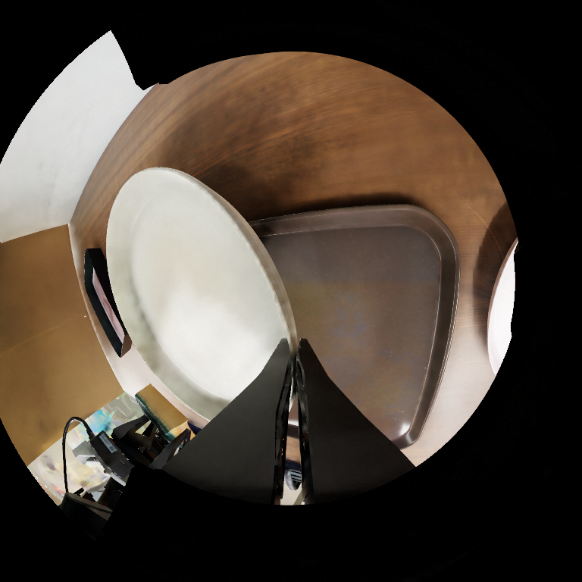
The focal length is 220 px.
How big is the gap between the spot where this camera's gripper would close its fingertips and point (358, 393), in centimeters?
16.8

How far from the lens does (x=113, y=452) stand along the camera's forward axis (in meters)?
0.118

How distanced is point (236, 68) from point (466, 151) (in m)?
0.261

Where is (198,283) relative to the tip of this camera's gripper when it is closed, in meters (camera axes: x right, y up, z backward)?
(-0.056, 0.032, -0.018)

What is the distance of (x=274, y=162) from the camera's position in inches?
7.25

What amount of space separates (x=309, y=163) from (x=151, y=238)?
0.144 metres

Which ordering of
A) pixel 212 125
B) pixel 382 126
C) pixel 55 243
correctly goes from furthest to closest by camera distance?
pixel 55 243, pixel 212 125, pixel 382 126

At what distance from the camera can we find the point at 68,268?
22.75 inches

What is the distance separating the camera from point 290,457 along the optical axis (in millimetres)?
331

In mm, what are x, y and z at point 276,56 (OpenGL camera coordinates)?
(-16, 254, -138)

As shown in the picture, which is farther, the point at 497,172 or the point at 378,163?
the point at 378,163

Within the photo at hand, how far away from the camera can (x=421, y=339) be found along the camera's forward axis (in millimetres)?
175

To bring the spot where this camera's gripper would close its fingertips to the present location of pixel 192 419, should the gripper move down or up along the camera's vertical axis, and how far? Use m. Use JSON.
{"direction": "down", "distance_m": 0.299}

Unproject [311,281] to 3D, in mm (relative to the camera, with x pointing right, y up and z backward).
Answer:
(19, 9, -204)

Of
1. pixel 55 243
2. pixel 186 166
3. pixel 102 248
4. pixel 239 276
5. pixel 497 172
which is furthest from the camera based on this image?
pixel 55 243

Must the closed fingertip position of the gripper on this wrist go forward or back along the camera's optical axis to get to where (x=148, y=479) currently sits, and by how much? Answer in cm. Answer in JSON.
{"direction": "back", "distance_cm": 9.2}

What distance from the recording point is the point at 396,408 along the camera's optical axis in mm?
207

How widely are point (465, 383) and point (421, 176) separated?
0.211 m

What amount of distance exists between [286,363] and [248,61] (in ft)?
1.001

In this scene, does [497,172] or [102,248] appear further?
[102,248]

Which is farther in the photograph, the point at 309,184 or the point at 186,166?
the point at 186,166

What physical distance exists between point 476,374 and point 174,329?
29.2 cm

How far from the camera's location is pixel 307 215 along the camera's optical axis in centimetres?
17.1

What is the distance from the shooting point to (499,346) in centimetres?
13.9

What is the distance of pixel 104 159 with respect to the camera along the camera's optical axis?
1.044ft

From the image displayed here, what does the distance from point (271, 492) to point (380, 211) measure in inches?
6.69

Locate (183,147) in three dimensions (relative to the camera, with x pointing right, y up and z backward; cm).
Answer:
(-14.2, 18.9, -22.0)
